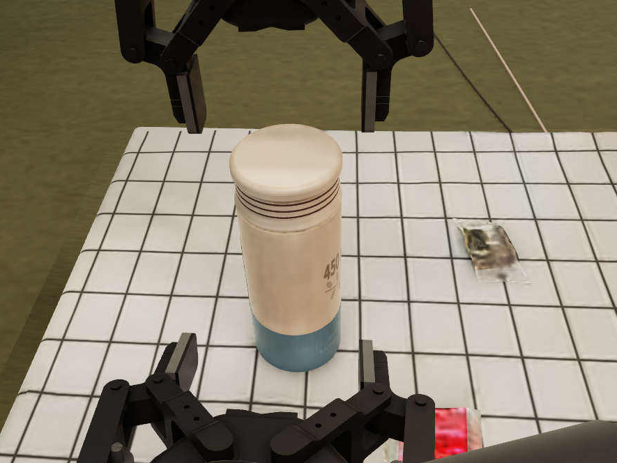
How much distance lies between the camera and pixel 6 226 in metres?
1.637

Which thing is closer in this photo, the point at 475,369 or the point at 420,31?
the point at 420,31

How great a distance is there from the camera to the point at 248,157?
351 millimetres

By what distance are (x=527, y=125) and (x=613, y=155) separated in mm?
1337

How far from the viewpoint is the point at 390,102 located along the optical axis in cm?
200.1

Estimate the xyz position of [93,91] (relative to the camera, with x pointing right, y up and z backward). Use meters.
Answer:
(-0.752, 0.490, -2.124)

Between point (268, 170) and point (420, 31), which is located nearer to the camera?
point (420, 31)

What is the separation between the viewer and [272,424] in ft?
0.859

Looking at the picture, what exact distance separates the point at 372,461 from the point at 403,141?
0.345 m

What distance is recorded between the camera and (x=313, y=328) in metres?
0.417

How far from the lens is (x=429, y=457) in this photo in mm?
245

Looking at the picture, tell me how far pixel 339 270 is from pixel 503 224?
0.691ft

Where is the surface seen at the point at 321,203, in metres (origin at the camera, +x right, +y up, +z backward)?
(0.007, 0.015, -0.347)

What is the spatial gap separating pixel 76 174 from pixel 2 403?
0.752m

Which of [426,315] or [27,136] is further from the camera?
[27,136]

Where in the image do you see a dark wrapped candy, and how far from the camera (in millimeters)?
[484,236], 533 millimeters

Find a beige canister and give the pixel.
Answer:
(292, 303)

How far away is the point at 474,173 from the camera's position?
1.983 ft

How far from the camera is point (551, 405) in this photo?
429mm
